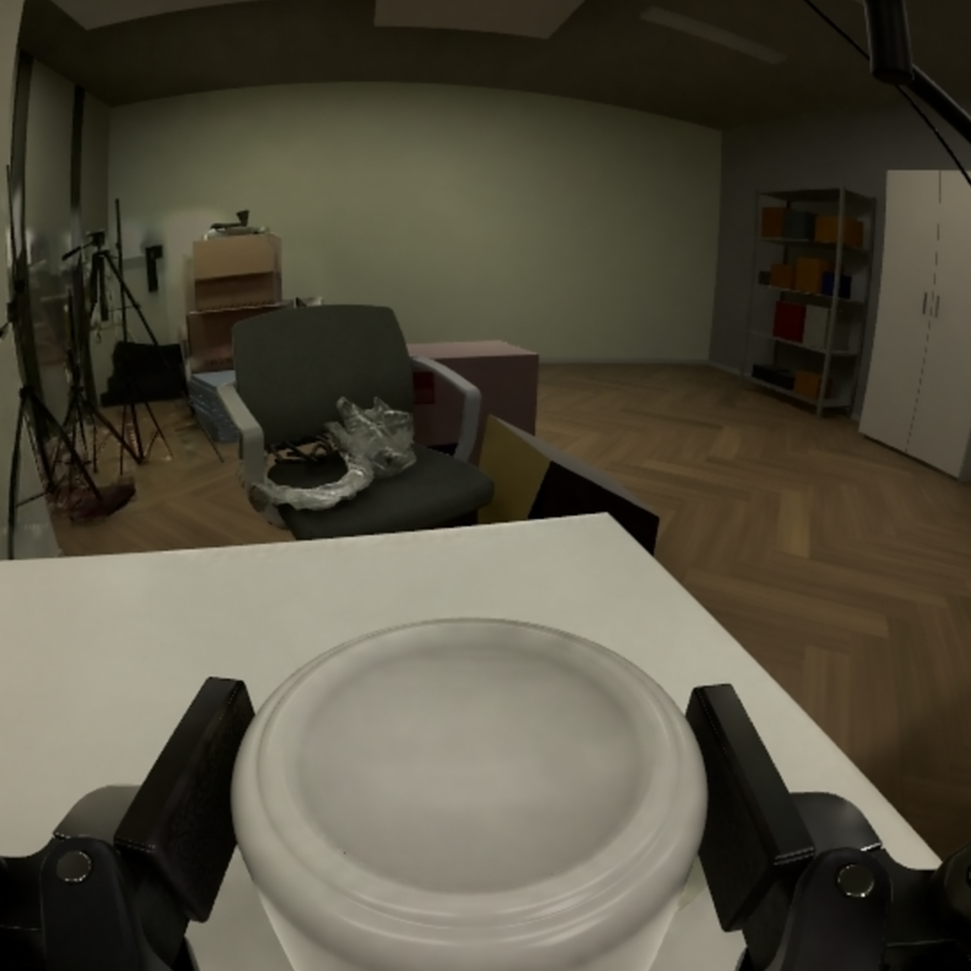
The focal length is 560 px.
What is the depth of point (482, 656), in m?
0.093
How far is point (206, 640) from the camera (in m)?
0.283
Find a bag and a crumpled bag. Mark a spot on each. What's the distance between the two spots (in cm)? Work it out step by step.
Bag: at (316, 498), depth ≈ 106.6 cm
Crumpled bag: at (378, 424), depth ≈ 127.7 cm
Difference in the image plane ≈ 18.7 cm
Depth difference = 127.7 − 106.6 = 21.1 cm
Straight-line distance = √(difference in the image plane² + depth difference²) = √(18.7² + 21.1²) = 28.2 cm
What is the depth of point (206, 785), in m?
0.065
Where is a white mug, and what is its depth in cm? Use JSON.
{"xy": [364, 853], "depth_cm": 5.5}
